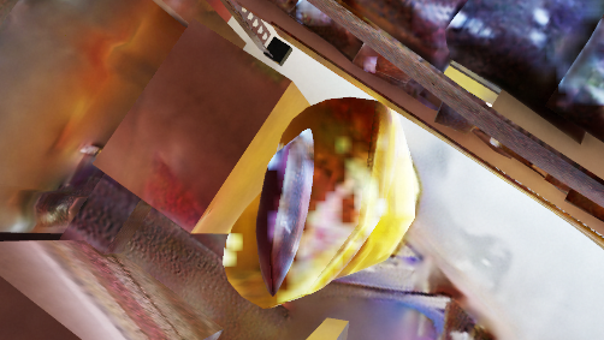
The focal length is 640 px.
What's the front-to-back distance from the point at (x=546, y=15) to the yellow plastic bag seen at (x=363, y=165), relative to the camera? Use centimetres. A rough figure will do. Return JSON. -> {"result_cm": 37}
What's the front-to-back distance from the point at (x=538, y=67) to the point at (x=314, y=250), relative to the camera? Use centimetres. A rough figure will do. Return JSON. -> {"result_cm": 37}
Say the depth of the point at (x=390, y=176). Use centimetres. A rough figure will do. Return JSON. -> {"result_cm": 92}
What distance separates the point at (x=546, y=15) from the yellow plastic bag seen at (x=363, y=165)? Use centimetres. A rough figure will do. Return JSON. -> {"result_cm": 39}
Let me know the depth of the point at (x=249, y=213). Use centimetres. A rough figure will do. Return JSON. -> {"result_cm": 92}
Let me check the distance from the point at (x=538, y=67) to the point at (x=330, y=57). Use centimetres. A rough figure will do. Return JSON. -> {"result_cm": 43}
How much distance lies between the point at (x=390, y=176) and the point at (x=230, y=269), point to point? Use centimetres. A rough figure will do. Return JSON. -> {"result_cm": 26}
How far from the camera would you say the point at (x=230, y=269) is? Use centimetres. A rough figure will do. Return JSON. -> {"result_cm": 85}
